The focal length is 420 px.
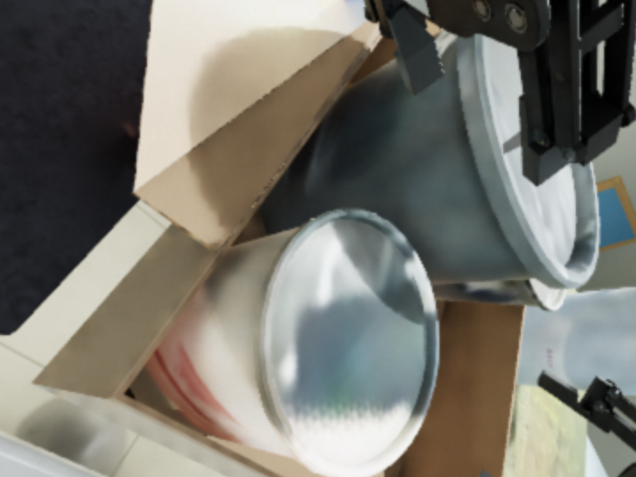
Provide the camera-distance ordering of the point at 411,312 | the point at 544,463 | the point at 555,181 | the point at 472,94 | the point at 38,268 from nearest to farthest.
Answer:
1. the point at 472,94
2. the point at 411,312
3. the point at 38,268
4. the point at 555,181
5. the point at 544,463

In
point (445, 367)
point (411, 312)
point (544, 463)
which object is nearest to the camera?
point (411, 312)

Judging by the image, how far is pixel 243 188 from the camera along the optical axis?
21.9 cm

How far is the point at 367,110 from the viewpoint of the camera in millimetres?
257

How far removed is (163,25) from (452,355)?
0.39m

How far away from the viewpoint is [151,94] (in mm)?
209

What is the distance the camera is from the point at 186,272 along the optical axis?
0.21m

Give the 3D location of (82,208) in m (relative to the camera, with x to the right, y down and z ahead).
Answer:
(-0.136, -0.019, 0.272)

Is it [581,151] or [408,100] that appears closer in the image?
[581,151]

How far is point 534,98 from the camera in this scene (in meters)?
0.10

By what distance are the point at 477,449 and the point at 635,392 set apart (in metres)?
0.25

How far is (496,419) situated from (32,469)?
735 mm

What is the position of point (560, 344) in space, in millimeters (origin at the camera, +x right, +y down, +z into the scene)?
(305, 133, 497)

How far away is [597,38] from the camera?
75 millimetres

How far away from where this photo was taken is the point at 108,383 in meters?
0.17

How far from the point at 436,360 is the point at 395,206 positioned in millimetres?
90

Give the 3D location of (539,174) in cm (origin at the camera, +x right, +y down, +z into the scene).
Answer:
(6.9, -2.0, 12.2)

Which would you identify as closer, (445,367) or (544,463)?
(445,367)

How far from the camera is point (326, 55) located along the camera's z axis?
0.28 meters

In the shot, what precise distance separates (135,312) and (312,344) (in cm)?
8.9

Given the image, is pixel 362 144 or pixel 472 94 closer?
pixel 472 94

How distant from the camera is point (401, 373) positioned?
217 millimetres

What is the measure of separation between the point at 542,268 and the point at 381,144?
11.3 centimetres
